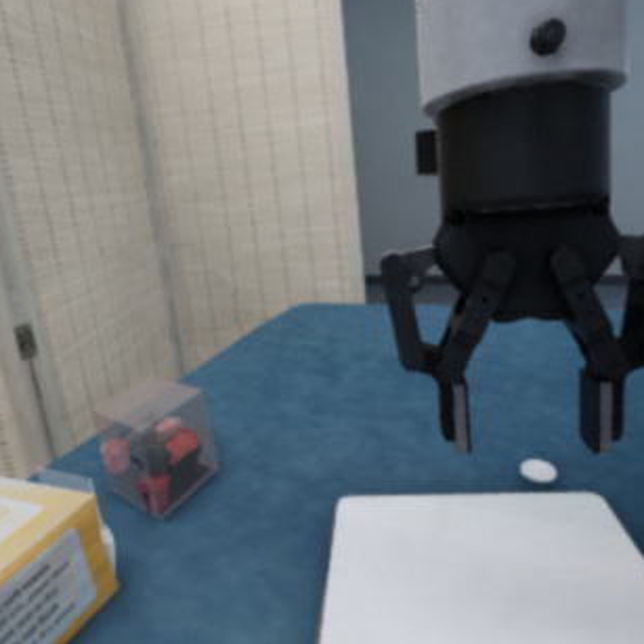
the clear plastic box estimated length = 126mm
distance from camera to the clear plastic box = 403mm
